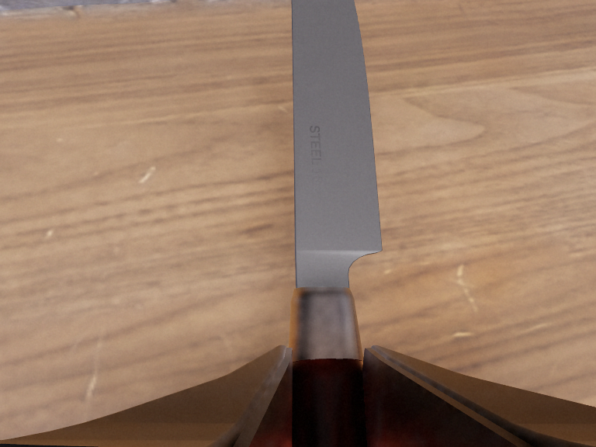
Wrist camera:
| the point at x=37, y=403 to the knife at x=341, y=141 dist | 5.2 inches. |
| range the point at x=11, y=413 to the point at x=376, y=256 | 5.4 inches. |
| closer: the knife at x=341, y=141 or the point at x=37, y=403 | The knife at x=341, y=141. |
| closest to lens, the point at x=50, y=169 or the point at x=11, y=413 | The point at x=11, y=413. |
| closest between the point at x=289, y=309 and the point at x=550, y=164 | The point at x=289, y=309. |
| the point at x=376, y=256 observed depth | 8.6 inches. |
| distance from camera to the point at x=136, y=123 | 9.2 inches. |
